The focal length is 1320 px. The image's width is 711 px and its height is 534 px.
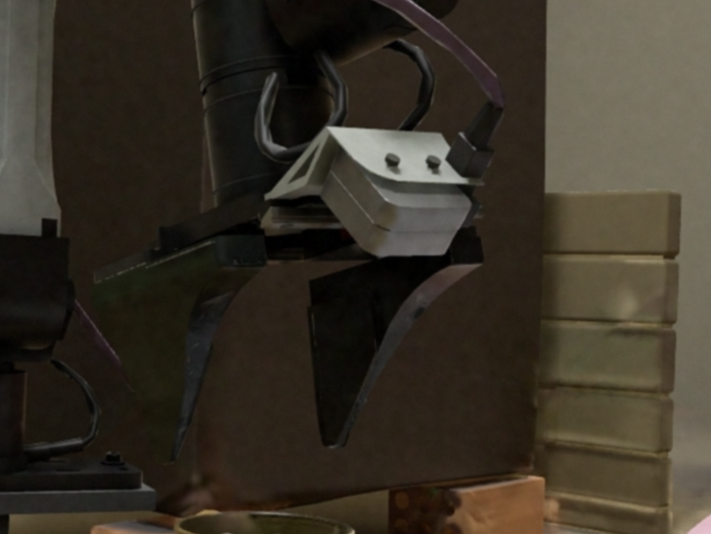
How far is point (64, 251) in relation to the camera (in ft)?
2.527

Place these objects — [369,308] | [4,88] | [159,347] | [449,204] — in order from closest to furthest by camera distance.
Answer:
1. [449,204]
2. [159,347]
3. [369,308]
4. [4,88]

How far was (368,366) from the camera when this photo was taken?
599 mm

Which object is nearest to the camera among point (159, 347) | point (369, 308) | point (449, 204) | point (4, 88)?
point (449, 204)

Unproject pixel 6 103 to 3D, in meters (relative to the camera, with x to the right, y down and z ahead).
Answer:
(-0.201, -0.094, 0.751)

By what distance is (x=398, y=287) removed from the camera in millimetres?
588

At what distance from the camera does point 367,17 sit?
20.17 inches

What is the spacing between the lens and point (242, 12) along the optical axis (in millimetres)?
559

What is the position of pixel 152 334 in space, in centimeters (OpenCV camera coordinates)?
(-8.3, 2.8, 54.2)

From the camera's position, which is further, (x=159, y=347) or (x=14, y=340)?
(x=14, y=340)

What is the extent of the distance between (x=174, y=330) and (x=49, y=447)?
302 millimetres

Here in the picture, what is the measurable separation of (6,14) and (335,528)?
41.1 cm

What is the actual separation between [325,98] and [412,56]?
41 mm

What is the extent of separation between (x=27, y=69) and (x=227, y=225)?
276 millimetres

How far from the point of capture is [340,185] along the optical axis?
0.492m

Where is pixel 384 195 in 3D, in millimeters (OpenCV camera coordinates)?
(10, -25, 474)

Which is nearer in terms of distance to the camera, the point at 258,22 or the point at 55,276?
the point at 258,22

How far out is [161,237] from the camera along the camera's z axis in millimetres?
574

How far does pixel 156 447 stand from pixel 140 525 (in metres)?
0.826

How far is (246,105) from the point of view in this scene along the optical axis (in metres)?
0.554

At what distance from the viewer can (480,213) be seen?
1.692ft

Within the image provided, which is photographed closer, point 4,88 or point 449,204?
point 449,204

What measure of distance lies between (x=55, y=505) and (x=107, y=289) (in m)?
0.259
